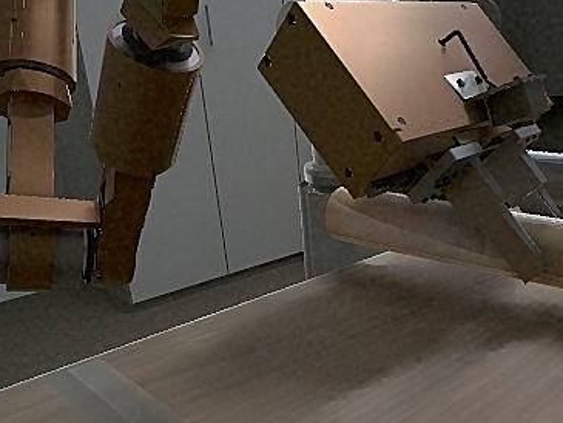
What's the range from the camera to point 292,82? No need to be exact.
32 cm.

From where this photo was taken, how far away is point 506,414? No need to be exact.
24 cm.

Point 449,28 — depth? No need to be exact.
36 cm.

